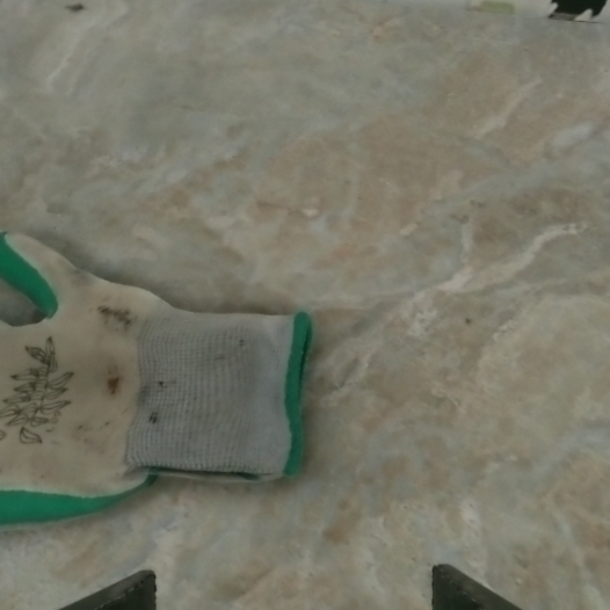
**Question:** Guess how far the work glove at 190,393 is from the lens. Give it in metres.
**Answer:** ~0.165 m

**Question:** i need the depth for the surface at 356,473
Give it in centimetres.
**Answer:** ~16.4 cm

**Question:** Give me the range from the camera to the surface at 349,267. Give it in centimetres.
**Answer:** ~21.3 cm

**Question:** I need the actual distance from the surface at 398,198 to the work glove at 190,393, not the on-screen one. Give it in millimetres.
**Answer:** ~153 mm

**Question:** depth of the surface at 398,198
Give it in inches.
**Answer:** ~9.2 in

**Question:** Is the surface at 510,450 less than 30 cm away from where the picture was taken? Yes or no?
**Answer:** yes

